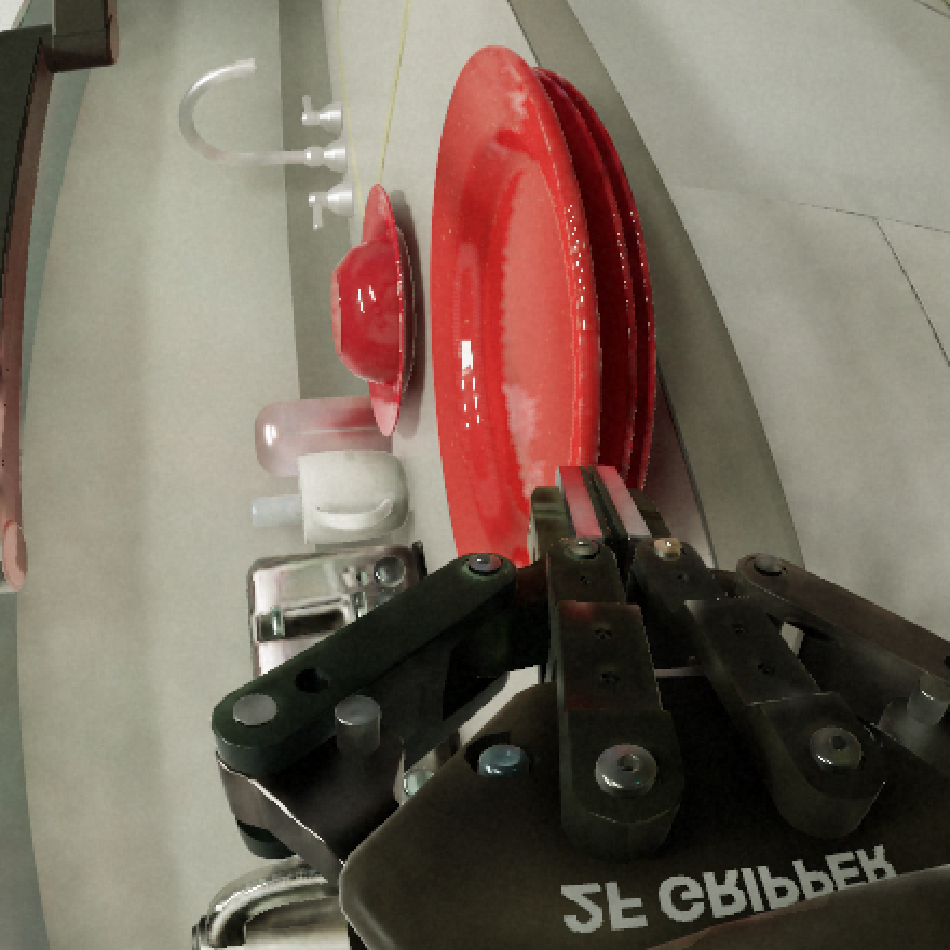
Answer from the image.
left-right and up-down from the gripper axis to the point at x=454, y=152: Left 0.032m / up 0.090m
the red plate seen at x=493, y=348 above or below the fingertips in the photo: Above
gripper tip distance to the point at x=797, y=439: 0.159m
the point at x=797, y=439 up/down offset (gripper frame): Down 0.021m
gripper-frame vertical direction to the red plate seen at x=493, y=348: Down
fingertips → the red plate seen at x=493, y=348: 0.202m
